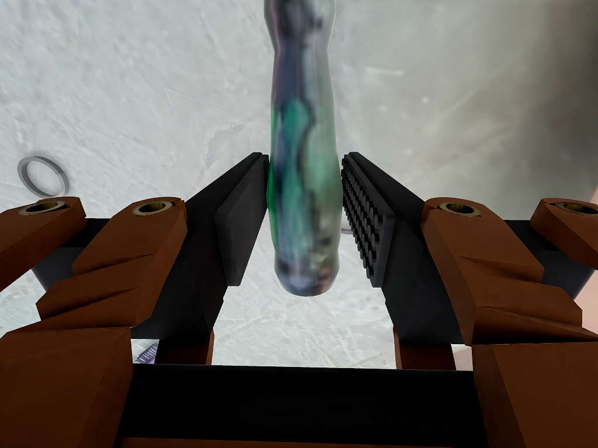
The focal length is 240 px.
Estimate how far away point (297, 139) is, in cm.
8.2
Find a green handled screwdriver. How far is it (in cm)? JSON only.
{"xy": [307, 102], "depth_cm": 7.8}
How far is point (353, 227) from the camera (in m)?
0.080
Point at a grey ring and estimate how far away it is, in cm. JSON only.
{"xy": [62, 177], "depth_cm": 16.1}
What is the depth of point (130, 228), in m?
0.034
